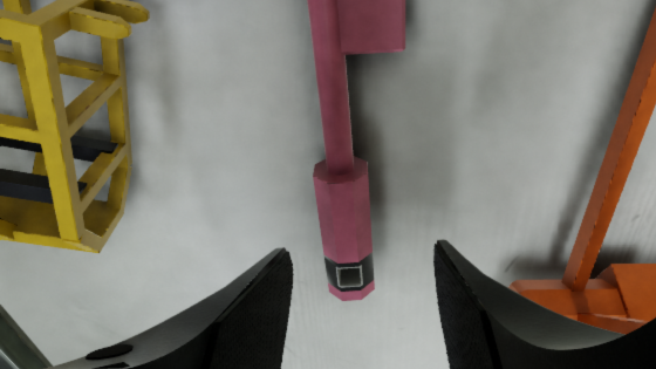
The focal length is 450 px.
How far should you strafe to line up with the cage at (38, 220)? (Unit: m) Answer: Left: 0.110 metres
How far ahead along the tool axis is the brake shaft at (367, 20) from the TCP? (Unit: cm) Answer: About 4.5 centimetres
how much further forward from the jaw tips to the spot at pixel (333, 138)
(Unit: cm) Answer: About 3.3 centimetres
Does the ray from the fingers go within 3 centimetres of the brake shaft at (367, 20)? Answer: Nope
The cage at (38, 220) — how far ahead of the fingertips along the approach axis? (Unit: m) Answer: About 0.015 metres
